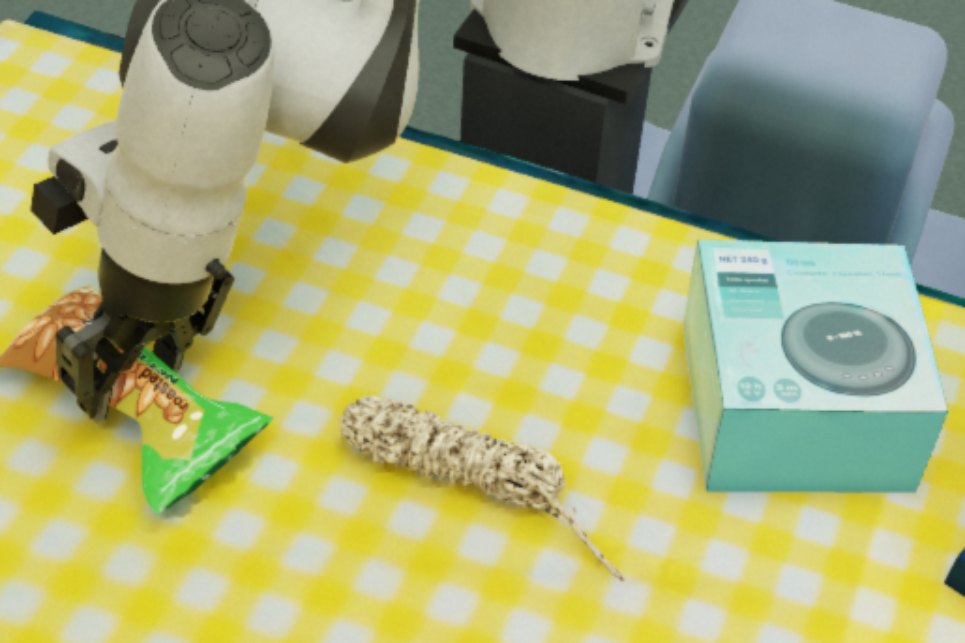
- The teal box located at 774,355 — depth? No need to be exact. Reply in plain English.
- Roughly 4 feet from the viewpoint.
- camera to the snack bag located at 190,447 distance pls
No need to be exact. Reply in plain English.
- Somewhere near 4 feet.
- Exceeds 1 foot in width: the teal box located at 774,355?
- Nope.
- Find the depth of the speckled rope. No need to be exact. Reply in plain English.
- 4 feet.
